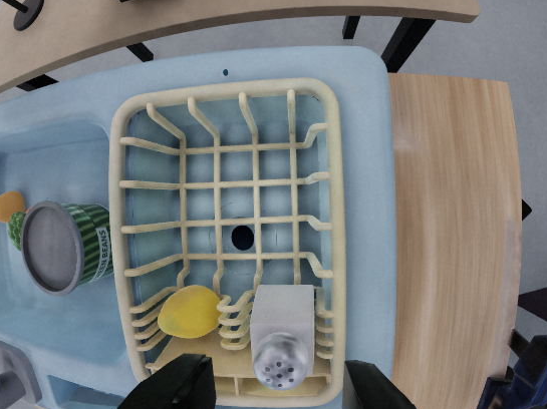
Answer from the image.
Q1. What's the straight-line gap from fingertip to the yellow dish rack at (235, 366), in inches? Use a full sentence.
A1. Distance from the claw tips to the yellow dish rack at (235, 366) is estimated at 2.5 in.

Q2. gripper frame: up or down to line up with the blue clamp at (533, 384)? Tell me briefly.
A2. Move the gripper down.

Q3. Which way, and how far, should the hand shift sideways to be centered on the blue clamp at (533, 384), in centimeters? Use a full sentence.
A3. Laterally, the blue clamp at (533, 384) lies away from the gripper tips by 20.6 cm to the right.

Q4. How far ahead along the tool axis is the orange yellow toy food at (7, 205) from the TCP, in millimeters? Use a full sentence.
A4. Counting only the direction the gripper points, the orange yellow toy food at (7, 205) is ahead of the jaw tips by 78 mm.

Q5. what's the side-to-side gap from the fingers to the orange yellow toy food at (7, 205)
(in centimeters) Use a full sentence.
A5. The horizontal offset in the image from the tool tip to the orange yellow toy food at (7, 205) is 25.9 cm to the left.

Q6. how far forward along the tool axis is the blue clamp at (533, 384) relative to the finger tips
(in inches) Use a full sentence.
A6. To be level with the blue clamp at (533, 384), the gripper must still advance 2.7 in.

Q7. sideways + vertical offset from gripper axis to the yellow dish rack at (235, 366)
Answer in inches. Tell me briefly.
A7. Move 1.2 in to the left and 0.9 in down.

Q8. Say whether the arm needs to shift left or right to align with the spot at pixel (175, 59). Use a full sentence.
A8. Relative to the end effector, the spot at pixel (175, 59) falls on the left.

